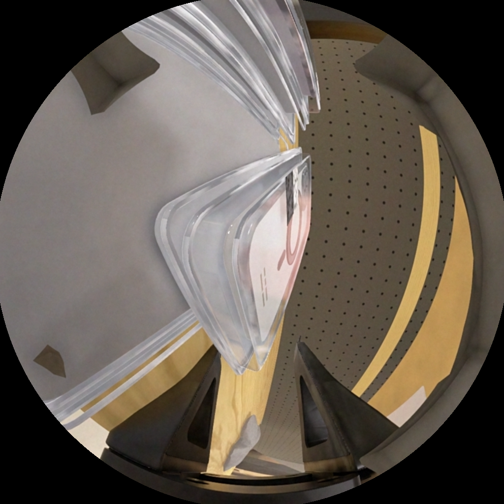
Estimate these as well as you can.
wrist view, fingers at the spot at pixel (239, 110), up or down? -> Up.
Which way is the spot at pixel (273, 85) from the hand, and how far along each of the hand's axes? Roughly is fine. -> Right by 0.01 meters; up by 0.15 meters; forward by 0.03 meters.
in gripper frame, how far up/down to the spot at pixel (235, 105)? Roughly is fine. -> Up by 0.12 meters.
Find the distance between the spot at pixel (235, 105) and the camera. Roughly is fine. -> 0.05 meters.
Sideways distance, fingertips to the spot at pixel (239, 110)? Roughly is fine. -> Left by 0.01 meters.
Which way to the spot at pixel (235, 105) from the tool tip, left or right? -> Left.
